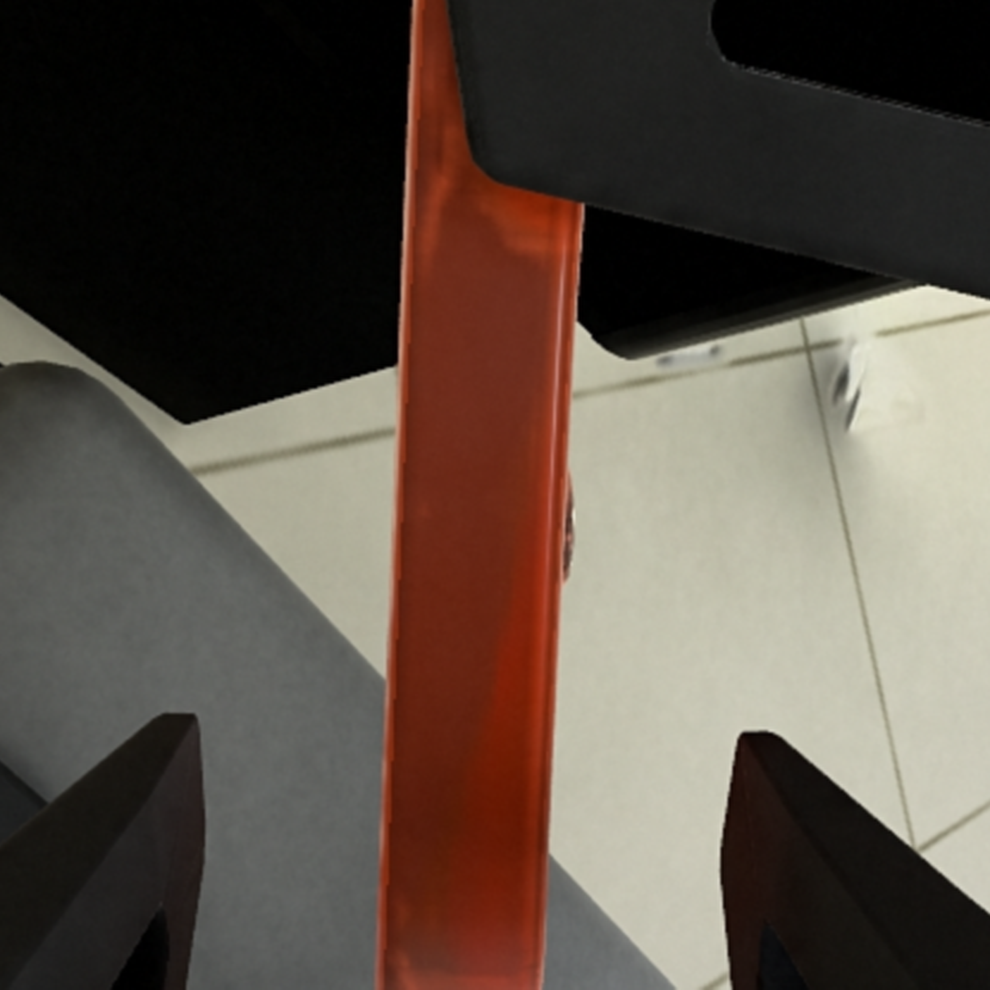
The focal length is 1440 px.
How far ahead of the fingertips is the surface at 299,170, measured along the gripper's pointing direction? Give it in centimeters. 41.7 cm
How far is it, along the gripper's heading, from the fingertips to the surface at 72,430? Give it in centimeters. 37.2 cm
Compute the lateral displacement of the surface at 299,170 from the center of the fingertips. Give it in centimeters. left 6.5 cm
You're trying to reach the surface at 72,430. Move left or right? left
